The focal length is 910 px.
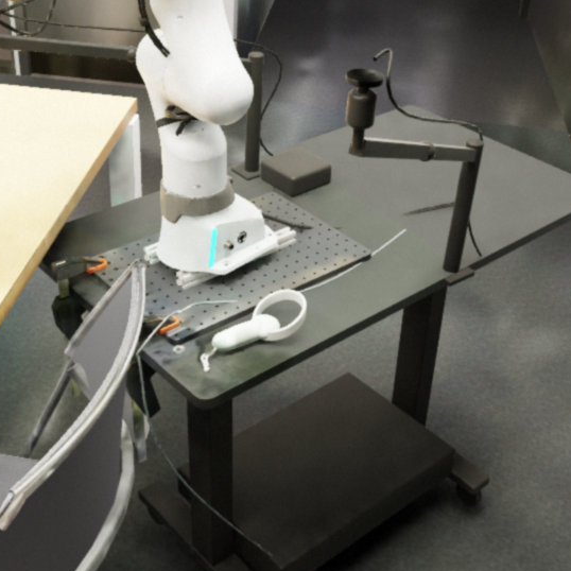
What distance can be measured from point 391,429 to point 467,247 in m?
0.74

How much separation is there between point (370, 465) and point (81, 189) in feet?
3.34

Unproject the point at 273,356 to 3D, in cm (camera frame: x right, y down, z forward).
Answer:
(-2.0, 11.5, 148.3)

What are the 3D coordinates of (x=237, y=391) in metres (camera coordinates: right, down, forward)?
(-0.076, 0.166, 1.426)

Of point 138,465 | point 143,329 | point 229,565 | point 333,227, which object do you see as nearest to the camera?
point 143,329

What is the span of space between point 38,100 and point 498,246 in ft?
3.49

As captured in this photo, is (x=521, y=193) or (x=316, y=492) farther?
(x=316, y=492)

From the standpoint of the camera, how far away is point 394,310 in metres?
1.62

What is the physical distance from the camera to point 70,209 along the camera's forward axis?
5.536ft

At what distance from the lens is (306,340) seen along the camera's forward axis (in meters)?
1.52

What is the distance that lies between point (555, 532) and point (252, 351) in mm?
1308

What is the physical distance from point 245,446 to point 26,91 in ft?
3.30

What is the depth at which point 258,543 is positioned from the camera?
2.05 meters

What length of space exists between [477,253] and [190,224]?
0.58m

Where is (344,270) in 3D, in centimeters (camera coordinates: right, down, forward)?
(11.0, -2.9, 169.8)

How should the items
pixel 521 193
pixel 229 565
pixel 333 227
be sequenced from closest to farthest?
pixel 333 227
pixel 521 193
pixel 229 565

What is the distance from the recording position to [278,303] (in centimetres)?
160.7

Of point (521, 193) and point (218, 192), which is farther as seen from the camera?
point (521, 193)

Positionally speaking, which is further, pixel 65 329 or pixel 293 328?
pixel 65 329

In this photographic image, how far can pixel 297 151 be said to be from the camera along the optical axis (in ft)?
6.57

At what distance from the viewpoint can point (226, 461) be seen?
6.383 feet

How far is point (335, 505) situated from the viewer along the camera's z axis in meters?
2.15

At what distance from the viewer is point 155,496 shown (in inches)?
89.54
